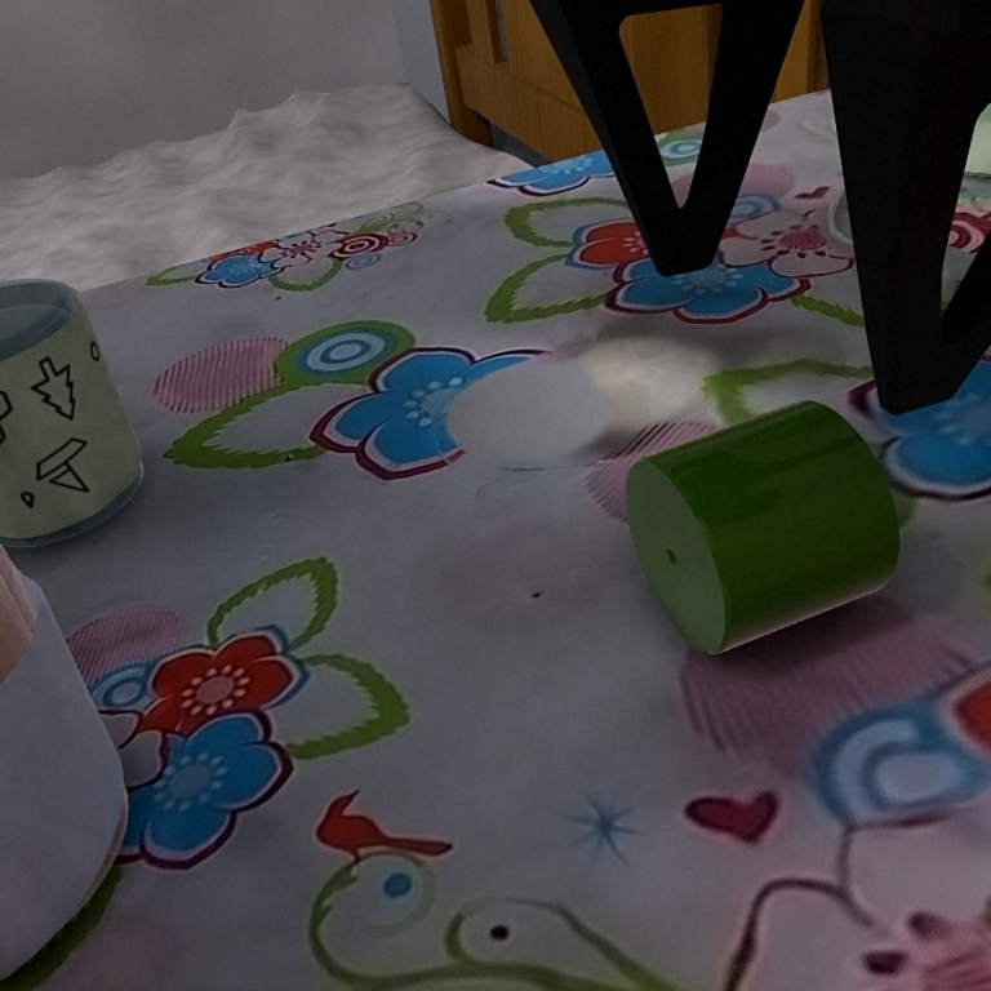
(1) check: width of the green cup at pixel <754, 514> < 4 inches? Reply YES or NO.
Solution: YES
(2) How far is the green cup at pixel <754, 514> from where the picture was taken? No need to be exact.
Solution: The green cup at pixel <754, 514> sits about 8 inches away.
